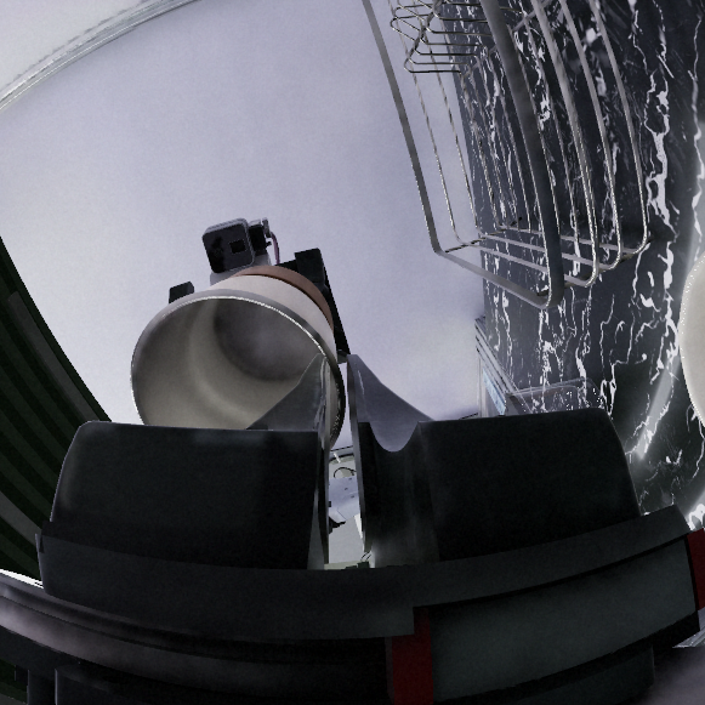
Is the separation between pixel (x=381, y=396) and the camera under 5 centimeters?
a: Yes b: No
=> b: No
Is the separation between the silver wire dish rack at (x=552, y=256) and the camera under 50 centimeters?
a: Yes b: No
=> a: Yes
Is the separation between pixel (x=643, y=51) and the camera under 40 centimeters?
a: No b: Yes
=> b: Yes
